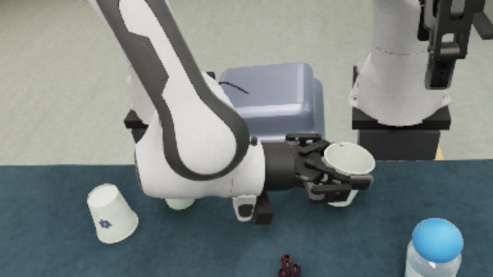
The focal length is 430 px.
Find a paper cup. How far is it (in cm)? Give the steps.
Pixel: (343, 162)
Opposite edges: (349, 142), (349, 174)
Span in pixels = 174 − 142 = 32 px
Real span ≈ 5.4 cm
Distance from the camera = focal length × real span ÷ span in pixels = 430 × 5.4 ÷ 32 = 72.6 cm
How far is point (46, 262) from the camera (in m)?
0.74
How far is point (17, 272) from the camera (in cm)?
73.7
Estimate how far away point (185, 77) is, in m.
0.44
